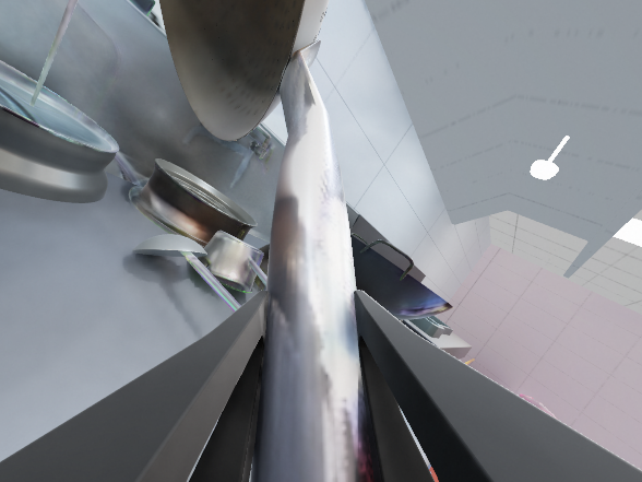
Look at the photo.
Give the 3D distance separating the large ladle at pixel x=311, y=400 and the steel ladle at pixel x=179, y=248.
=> 453 mm
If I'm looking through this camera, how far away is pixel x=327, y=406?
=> 70 mm
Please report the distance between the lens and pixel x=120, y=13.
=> 674 mm
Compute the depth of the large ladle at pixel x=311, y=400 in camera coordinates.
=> 70 mm
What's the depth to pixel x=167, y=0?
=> 275 mm
